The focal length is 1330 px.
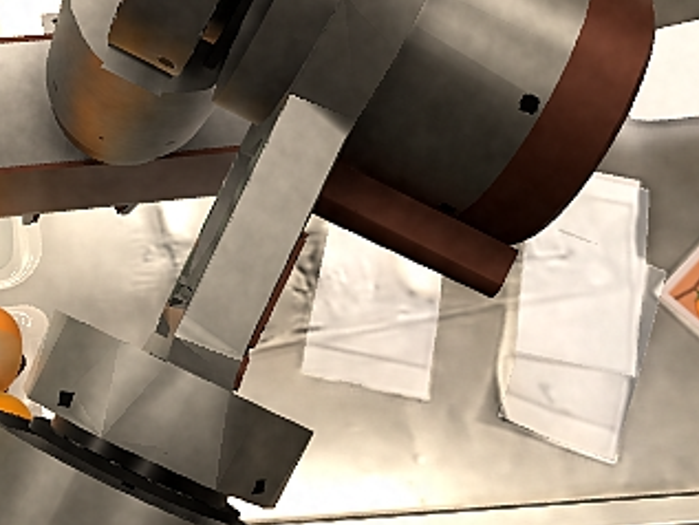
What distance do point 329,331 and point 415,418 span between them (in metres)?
0.06

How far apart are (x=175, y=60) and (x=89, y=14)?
5.1 centimetres

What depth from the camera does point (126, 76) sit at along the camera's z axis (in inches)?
12.79

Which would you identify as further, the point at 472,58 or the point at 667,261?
the point at 667,261

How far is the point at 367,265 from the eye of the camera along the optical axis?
0.70m

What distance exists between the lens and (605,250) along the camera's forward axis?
0.73 metres

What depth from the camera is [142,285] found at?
67.0 cm

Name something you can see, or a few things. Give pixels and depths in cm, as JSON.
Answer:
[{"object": "backing papers", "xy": [556, 296], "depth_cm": 71.2}]

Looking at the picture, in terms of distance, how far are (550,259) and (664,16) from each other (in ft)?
0.62

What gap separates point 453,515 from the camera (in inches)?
24.72

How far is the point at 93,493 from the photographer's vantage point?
0.823ft

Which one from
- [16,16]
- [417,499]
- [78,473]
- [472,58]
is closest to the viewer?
[78,473]

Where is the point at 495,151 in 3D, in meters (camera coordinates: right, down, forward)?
(0.030, -0.023, 0.282)

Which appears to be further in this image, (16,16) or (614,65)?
(16,16)

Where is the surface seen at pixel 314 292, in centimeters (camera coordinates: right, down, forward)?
(-1.8, 1.5, 68.8)

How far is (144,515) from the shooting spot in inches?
9.91

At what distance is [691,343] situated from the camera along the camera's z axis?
2.354 feet

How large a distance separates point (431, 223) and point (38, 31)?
0.48 meters
